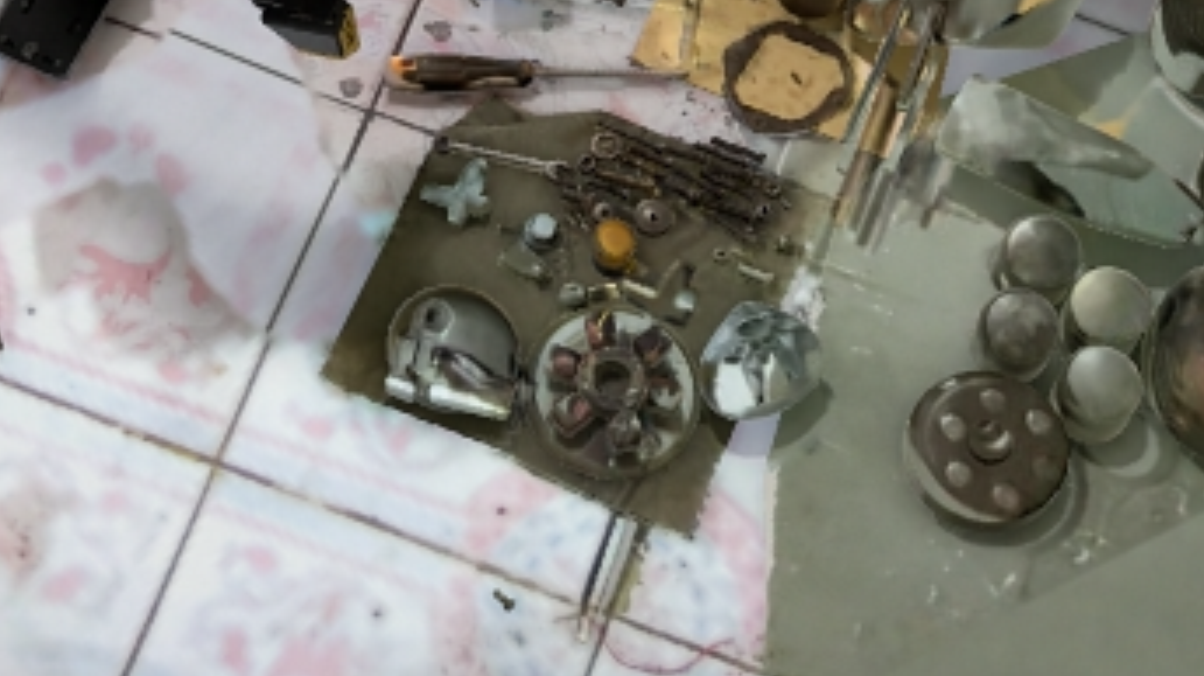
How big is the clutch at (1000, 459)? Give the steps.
Physical span: about 11.2 cm
Edge pixels: (910, 414), (1060, 489)
Apparent span = sqrt((1060 - 910)^2 + (489 - 414)^2) = 168 px
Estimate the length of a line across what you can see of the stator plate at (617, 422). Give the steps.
Physical span: about 12.3 cm
Edge pixels: (610, 304), (610, 478)
Apparent span = 478 - 304 = 174 px
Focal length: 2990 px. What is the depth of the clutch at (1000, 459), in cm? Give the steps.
Depth = focal length * physical span / apparent span = 2990 * 11.2 / 168 = 199.3 cm
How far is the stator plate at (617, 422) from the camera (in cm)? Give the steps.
Depth = focal length * physical span / apparent span = 2990 * 12.3 / 174 = 211.4 cm
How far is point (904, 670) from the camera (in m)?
2.052
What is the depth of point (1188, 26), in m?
2.185
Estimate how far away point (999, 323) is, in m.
2.107
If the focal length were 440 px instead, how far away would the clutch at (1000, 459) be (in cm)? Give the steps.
Depth = focal length * physical span / apparent span = 440 * 11.2 / 168 = 29.3 cm
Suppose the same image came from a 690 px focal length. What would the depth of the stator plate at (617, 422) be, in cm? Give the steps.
Depth = focal length * physical span / apparent span = 690 * 12.3 / 174 = 48.8 cm
